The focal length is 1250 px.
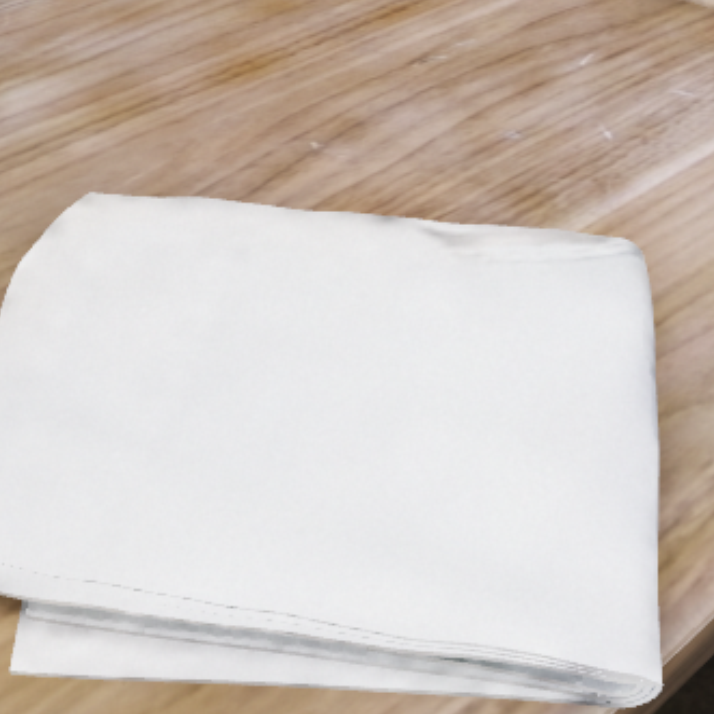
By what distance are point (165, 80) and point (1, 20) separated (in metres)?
0.06

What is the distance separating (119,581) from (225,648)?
0.03m

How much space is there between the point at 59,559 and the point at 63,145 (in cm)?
16.1

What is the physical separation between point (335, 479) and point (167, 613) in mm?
45

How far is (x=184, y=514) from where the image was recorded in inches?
10.40

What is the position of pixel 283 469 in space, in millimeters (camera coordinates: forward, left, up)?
(273, 15, -24)

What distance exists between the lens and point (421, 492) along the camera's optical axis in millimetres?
268

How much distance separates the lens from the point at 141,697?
0.25 m

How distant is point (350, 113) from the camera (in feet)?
1.31

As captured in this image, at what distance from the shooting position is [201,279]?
0.32 m

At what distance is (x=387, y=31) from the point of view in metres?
0.44

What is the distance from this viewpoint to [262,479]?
0.888ft

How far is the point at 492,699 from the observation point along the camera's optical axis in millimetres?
245

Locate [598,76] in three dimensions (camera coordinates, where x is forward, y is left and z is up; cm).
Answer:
(42.1, -8.3, 9.6)

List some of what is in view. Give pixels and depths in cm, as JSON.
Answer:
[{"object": "white folded cloth", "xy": [363, 512], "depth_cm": 26.5}]
